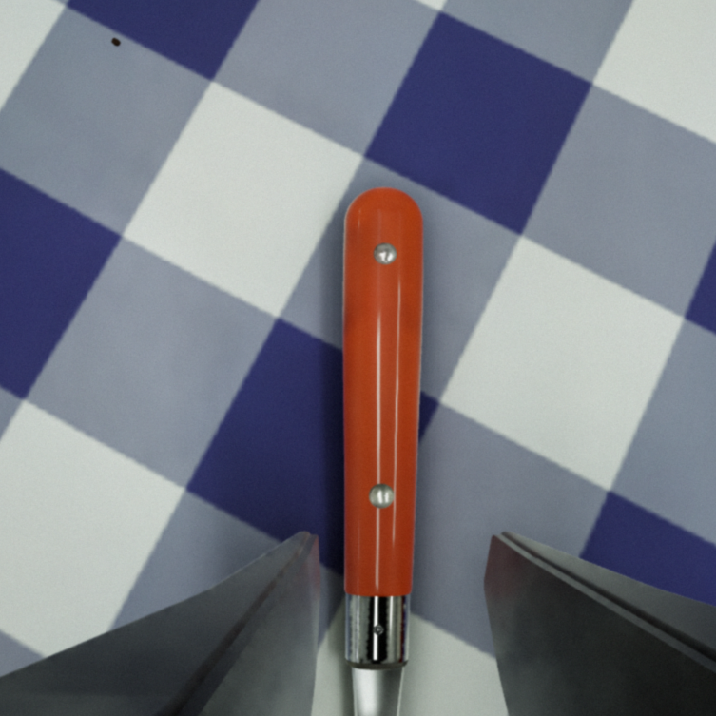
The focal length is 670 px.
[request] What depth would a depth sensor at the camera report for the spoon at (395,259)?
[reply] about 141 millimetres
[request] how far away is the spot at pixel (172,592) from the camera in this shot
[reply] about 144 millimetres
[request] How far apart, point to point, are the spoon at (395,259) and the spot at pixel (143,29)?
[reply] about 89 millimetres
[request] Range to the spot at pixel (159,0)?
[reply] about 167 millimetres
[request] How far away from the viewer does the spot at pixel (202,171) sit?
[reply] about 160 millimetres
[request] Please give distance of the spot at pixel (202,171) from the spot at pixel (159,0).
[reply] about 47 millimetres
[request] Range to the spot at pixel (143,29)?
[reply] about 166 millimetres
